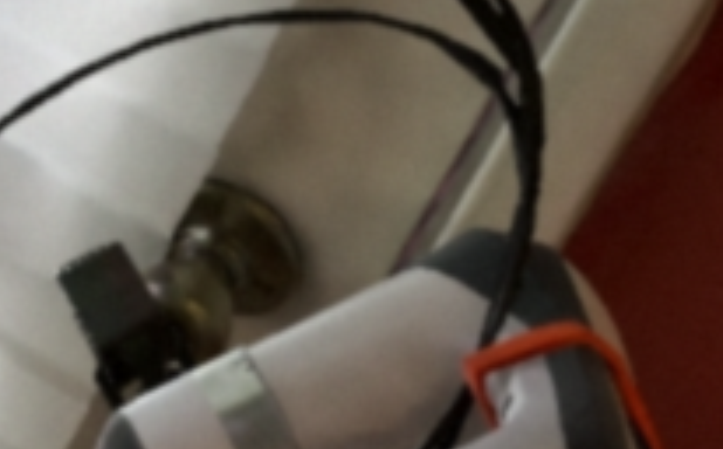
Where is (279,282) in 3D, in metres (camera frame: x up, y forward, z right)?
(-0.022, 1.947, -0.032)

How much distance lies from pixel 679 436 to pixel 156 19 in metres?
0.255

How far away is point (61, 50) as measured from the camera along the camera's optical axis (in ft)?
6.238

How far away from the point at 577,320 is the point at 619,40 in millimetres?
213

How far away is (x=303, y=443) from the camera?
159.7cm

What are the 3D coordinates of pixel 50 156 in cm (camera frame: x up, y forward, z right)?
(2.6, 192.9, -11.8)

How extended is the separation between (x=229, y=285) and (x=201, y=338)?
42mm

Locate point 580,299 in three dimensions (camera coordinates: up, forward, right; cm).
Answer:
(-2.4, 161.2, 7.0)

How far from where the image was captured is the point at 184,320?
6.251 ft

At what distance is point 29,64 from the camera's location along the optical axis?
1922mm

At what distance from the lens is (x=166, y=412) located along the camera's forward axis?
161.2 cm

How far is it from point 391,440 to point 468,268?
6.4cm

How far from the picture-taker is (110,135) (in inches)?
75.70

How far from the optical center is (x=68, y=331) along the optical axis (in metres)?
2.007

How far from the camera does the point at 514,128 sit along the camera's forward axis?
1582 millimetres

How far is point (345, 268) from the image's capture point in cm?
193.9
